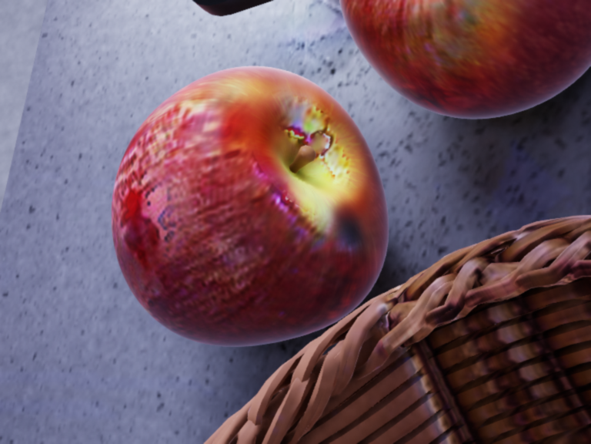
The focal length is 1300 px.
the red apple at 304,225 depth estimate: 32.8cm.
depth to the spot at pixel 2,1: 170.5cm.
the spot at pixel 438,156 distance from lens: 38.5cm.
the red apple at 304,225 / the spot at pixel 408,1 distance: 6.3cm.
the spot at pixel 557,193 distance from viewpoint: 36.3cm.
